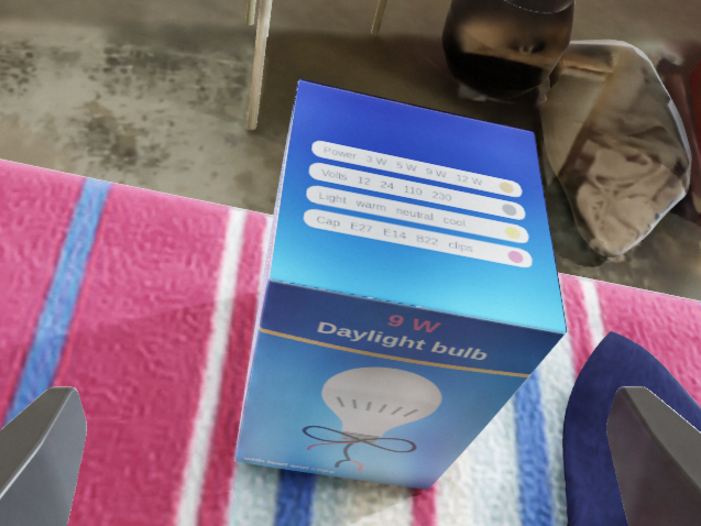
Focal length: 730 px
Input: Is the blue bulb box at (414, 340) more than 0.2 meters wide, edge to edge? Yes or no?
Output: No.
